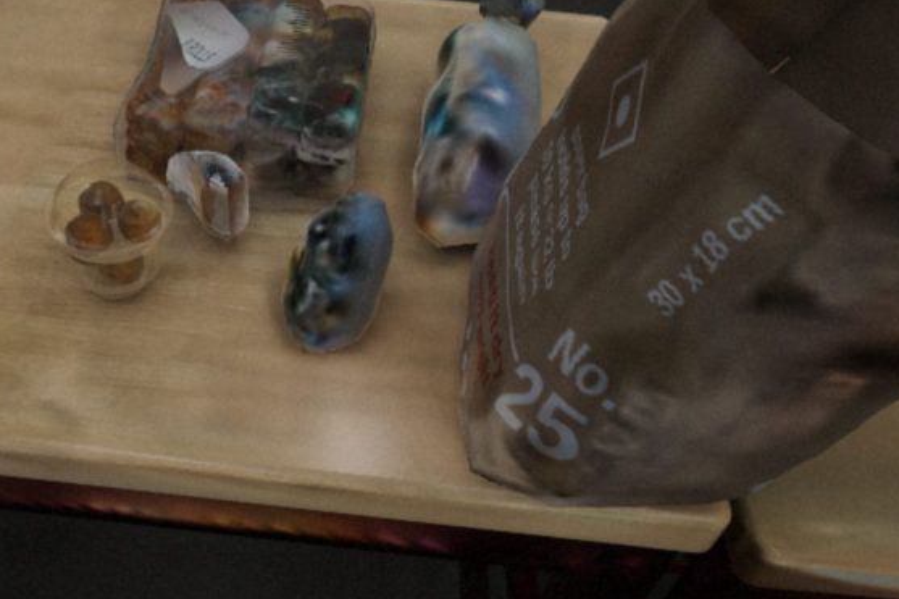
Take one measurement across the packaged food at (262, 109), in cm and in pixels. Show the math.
Physical span ≈ 18.1 cm
Opposite edges: (130, 88), (361, 126)
Span in the image = √((361 - 130)² + (126 - 88)²) = 234 px
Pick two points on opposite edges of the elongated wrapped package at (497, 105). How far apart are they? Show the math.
Physical span ≈ 9.7 cm
Opposite edges: (426, 95), (542, 112)
Span in the image = √((542 - 426)² + (112 - 95)²) = 117 px
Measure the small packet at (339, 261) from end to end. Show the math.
Physical span ≈ 11.9 cm
Opposite edges: (312, 351), (361, 190)
Span in the image = √((361 - 312)² + (351 - 190)²) = 168 px
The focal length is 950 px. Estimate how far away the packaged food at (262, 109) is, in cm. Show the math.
Depth = focal length · physical span / span in the image = 950 · 18.1 / 234 = 73.5 cm
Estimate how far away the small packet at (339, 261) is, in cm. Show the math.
Depth = focal length · physical span / span in the image = 950 · 11.9 / 168 = 67.3 cm
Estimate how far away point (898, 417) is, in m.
0.653
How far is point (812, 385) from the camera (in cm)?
43.8
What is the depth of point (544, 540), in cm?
65.3
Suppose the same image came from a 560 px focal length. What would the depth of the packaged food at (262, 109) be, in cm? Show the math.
Depth = focal length · physical span / span in the image = 560 · 18.1 / 234 = 43.3 cm
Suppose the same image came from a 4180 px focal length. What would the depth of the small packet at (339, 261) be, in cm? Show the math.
Depth = focal length · physical span / span in the image = 4180 · 11.9 / 168 = 296.1 cm
